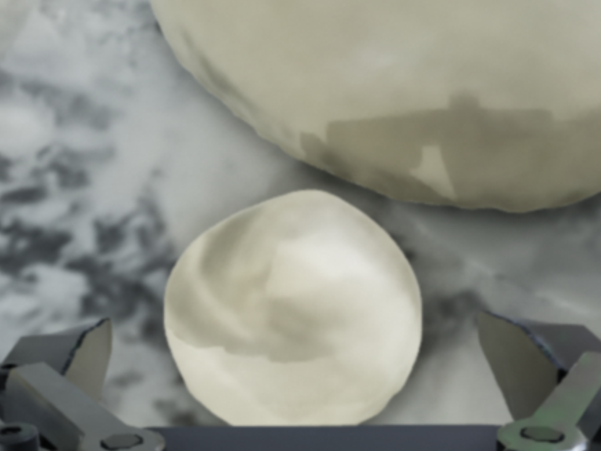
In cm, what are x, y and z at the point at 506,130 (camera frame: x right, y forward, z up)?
(5.0, 24.3, 2.3)

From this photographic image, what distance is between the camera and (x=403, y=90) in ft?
0.791

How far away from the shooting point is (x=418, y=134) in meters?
0.250

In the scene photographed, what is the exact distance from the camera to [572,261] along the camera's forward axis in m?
0.266

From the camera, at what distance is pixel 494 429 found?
0.143 m

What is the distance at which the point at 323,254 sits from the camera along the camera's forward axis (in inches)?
8.89

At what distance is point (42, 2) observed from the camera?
0.984ft

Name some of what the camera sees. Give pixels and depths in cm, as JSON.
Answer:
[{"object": "small pale dough ball", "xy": [306, 265], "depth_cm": 22.4}]

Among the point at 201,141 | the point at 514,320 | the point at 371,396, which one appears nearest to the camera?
the point at 514,320

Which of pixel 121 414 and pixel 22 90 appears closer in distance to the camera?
pixel 121 414

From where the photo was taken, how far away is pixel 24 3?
29.9cm

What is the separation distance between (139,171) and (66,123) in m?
0.027

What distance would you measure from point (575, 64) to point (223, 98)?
0.319 ft

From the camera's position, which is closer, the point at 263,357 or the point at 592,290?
the point at 263,357

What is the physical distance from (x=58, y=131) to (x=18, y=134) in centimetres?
1.1

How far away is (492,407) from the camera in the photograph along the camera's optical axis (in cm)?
24.7

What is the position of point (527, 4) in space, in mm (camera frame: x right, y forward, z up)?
(53, 234, 51)

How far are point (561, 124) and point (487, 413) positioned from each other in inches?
2.84
